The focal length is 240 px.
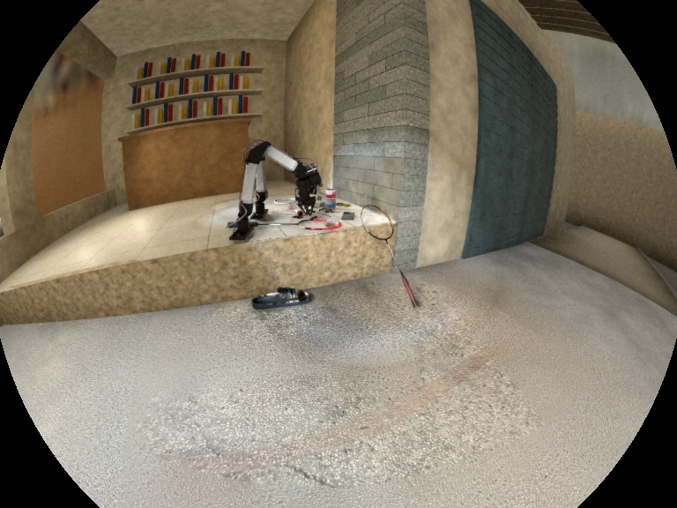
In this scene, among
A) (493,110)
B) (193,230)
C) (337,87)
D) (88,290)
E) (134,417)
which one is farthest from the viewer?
(337,87)

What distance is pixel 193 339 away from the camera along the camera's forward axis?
0.863 metres

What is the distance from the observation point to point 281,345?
0.911 meters

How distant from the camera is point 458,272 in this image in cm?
164.5

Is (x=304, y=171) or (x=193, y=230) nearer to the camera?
(x=304, y=171)

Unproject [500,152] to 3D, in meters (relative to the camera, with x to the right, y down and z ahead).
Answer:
(1.462, -0.920, 1.693)

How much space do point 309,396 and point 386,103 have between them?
160.7 cm

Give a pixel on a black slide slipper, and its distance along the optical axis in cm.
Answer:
[285,295], 115.4 cm

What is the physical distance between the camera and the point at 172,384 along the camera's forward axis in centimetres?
62.9

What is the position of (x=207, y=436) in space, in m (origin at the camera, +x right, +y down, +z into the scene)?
(-0.381, 0.529, 0.483)

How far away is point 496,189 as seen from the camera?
182.0 cm

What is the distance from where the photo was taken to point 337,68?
1748mm

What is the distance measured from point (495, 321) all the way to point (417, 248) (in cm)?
74.4

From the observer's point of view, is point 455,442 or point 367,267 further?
point 367,267

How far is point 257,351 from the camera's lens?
86.3 cm

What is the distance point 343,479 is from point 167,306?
3.679 feet

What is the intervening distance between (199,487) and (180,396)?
13.45 inches

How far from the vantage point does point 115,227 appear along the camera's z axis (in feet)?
4.744
